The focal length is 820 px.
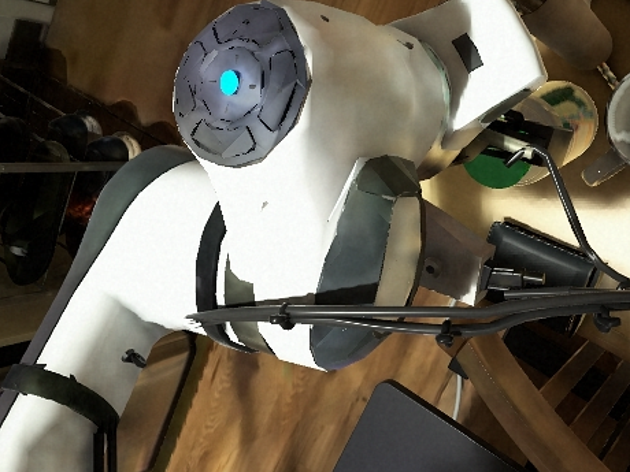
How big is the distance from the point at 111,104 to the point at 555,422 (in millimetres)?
1620

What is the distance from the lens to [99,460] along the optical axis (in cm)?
40.4

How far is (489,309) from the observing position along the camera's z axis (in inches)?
12.94

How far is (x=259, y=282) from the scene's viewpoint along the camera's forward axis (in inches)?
14.97

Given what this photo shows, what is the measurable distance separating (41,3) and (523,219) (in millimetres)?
1695

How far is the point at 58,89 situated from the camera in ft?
7.23

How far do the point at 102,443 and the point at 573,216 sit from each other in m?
0.28

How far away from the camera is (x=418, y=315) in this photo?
1.099 feet

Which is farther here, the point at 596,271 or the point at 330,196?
the point at 596,271

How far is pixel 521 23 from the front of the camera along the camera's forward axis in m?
0.44

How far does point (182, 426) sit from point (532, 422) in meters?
1.48

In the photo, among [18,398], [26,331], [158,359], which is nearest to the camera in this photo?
[18,398]

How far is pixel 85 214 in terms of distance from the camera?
5.769 ft

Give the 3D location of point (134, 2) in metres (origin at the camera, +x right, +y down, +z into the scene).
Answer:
(-0.442, -0.575, 2.052)

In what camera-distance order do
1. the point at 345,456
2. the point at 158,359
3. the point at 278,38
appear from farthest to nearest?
the point at 158,359 > the point at 345,456 > the point at 278,38

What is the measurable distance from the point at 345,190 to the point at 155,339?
15.5cm

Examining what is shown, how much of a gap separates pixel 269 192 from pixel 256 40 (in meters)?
0.06

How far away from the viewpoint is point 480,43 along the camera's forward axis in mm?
442

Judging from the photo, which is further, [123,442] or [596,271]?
[123,442]

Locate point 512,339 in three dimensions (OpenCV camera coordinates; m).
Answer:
(0.378, 0.199, 1.541)

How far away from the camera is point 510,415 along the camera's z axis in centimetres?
75.6

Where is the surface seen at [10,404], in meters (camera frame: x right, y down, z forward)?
(-0.144, 0.080, 0.388)

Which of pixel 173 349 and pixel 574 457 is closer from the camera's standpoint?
pixel 574 457
